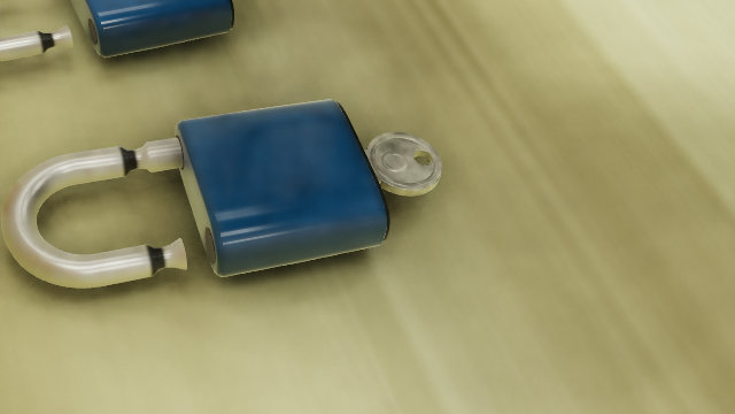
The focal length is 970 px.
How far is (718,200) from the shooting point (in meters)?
0.217

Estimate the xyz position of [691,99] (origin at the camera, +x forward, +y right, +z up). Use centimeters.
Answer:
(23.8, 8.0, 2.6)

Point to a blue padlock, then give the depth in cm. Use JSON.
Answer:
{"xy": [319, 189], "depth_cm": 18.0}

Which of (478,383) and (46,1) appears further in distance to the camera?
(46,1)

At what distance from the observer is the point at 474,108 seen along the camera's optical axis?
0.729ft

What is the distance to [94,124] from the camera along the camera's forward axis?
0.200m

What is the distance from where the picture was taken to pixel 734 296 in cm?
20.0

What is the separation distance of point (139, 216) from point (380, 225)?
4.7 centimetres

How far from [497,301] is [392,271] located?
0.021 m

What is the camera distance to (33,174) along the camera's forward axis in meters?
0.176

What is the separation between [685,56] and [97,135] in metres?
0.147

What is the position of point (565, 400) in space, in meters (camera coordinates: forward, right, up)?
(0.177, 0.036, -0.035)

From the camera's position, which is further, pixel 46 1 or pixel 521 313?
pixel 46 1

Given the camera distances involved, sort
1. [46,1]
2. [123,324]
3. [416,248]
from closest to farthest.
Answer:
[123,324] → [416,248] → [46,1]

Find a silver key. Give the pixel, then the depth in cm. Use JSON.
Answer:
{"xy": [396, 167], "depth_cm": 19.6}

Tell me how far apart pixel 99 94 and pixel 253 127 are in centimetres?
4.0

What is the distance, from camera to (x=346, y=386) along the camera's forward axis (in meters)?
0.171

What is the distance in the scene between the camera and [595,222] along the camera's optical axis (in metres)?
0.206

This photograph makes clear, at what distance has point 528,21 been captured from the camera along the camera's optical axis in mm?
246
